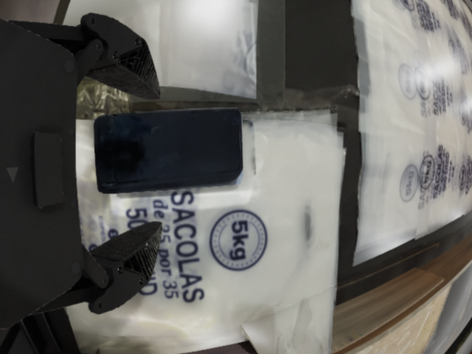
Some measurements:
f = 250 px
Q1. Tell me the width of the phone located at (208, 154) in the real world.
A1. 7.7 cm

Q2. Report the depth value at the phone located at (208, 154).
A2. 24.0 cm

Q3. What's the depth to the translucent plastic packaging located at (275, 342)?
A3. 24.3 cm

